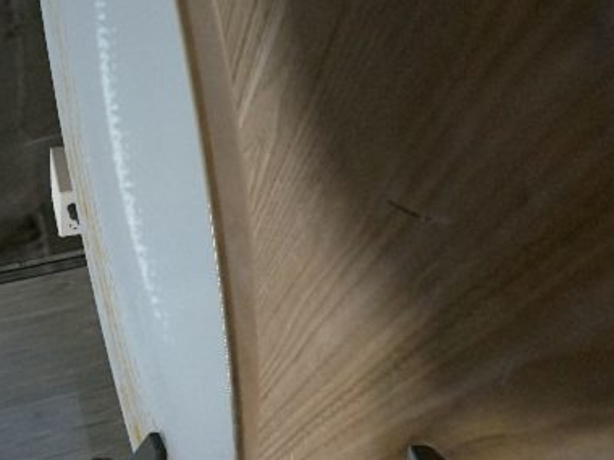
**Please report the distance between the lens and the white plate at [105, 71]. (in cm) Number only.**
27

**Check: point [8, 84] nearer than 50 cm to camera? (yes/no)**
no

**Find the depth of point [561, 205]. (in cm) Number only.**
20

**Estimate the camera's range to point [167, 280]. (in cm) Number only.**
23

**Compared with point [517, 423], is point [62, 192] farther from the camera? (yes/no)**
yes

